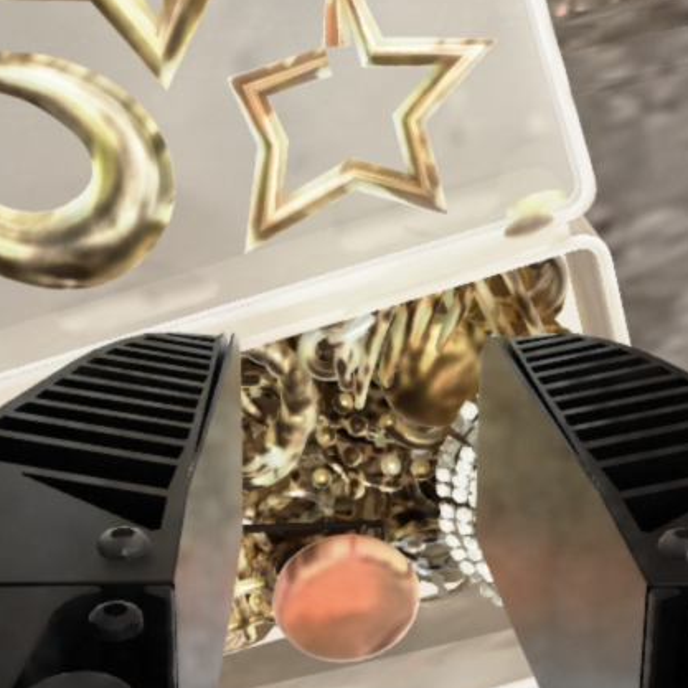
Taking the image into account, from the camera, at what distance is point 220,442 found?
134 mm

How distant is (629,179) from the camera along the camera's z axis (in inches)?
8.17

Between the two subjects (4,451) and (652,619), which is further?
(4,451)

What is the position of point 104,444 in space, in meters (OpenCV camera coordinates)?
(-0.021, 0.009, 0.124)

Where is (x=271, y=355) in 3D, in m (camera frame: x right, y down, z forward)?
(-0.010, 0.002, 0.202)

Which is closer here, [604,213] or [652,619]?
[652,619]

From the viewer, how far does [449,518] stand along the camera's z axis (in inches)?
8.34

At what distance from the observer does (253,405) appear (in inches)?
8.29

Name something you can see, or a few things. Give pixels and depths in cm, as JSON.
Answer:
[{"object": "gold star charm", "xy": [411, 127], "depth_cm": 17.6}, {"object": "round peach disc", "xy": [350, 576], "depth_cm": 21.5}, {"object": "gold crescent hoop earring", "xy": [58, 253], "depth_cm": 17.6}]

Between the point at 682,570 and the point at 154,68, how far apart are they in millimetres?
99

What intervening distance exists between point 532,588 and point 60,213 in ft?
0.254

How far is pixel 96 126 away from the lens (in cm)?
17.3

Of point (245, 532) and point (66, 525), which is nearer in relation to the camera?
point (66, 525)

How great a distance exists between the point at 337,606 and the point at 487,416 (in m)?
0.070

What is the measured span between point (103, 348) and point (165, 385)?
0.040ft

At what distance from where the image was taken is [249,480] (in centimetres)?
21.4

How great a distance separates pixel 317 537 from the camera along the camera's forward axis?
0.729ft

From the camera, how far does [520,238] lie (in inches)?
7.06
